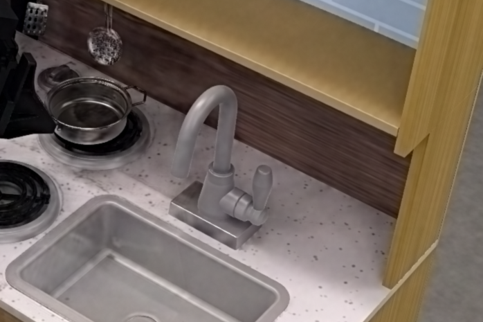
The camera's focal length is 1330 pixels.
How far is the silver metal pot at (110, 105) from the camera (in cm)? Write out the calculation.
True span ≈ 9.8 cm
Edges: (44, 101), (126, 118)
Span in the image = √((126 - 44)² + (118 - 101)²) = 84 px
Depth = focal length × true span / span in the image = 1330 × 9.8 / 84 = 155.2 cm
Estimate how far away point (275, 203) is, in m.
1.515
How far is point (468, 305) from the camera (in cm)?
227.5
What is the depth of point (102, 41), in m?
1.609
